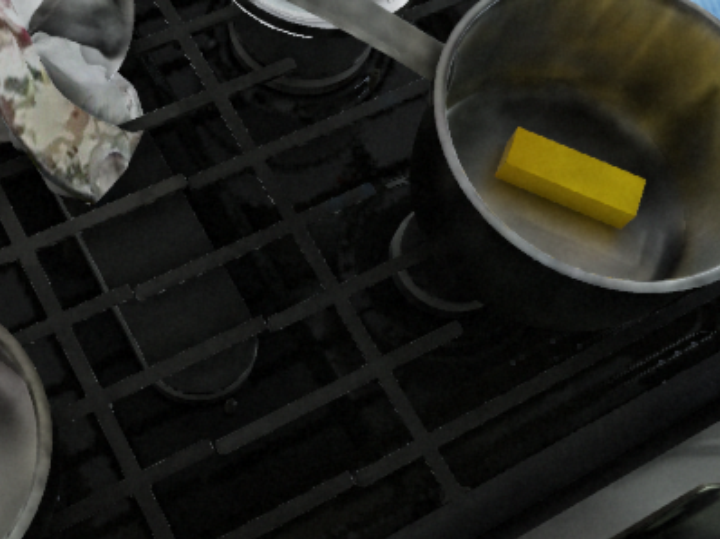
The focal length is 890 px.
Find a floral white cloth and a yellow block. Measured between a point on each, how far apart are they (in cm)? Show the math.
Floral white cloth: at (76, 98), depth ≈ 53.2 cm
Yellow block: at (615, 205), depth ≈ 52.6 cm
Gap across the image ≈ 32.7 cm
Depth gap = 53.2 − 52.6 = 0.6 cm
Straight-line distance = √(gap across the image² + depth gap²) = √(32.7² + 0.6²) = 32.7 cm
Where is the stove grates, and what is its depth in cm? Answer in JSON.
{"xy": [637, 424], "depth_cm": 51.3}
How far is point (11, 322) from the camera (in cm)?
56.4
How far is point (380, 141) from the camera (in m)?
0.632
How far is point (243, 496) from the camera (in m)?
0.538
